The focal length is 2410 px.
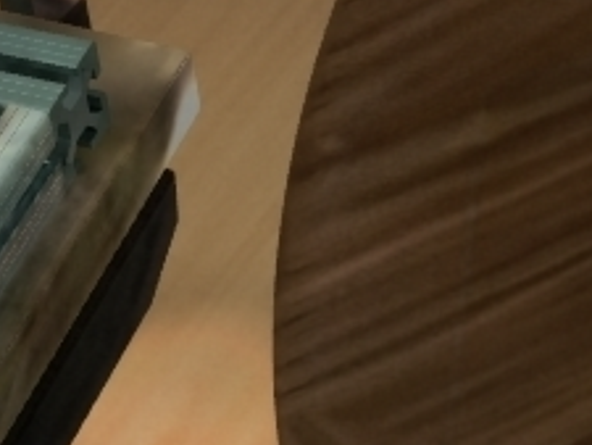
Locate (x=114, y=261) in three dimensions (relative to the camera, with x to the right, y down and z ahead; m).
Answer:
(-0.063, 0.014, 0.843)

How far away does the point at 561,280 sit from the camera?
485 millimetres

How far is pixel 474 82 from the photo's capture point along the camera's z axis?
53.2 cm

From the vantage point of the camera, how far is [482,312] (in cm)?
48.1

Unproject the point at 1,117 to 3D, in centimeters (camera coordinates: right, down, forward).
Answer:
(-9.6, -3.4, 79.0)

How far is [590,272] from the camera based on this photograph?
1.593ft

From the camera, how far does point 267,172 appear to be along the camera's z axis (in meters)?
1.939

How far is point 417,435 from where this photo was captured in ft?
1.509

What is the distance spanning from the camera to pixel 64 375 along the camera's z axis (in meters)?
0.815

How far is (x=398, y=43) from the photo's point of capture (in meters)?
0.546

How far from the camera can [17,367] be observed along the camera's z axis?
781 mm

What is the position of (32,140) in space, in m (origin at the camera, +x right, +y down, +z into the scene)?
(-0.085, -0.026, 0.784)

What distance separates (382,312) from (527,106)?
0.221 ft
